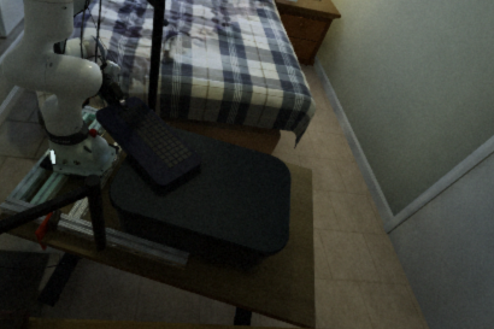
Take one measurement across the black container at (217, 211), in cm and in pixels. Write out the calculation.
Physical size ≈ 51.3 cm
Edges: (118, 170), (289, 222)
Size in the image = √((289 − 118)² + (222 − 170)²) = 179 px
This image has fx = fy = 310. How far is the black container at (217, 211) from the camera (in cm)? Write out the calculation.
Depth = focal length × physical size / size in the image = 310 × 51.3 / 179 = 88.8 cm
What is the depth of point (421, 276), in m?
1.754
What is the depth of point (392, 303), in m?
1.725
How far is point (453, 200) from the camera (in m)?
1.619
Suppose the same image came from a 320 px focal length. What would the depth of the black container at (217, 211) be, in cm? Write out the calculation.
Depth = focal length × physical size / size in the image = 320 × 51.3 / 179 = 91.7 cm
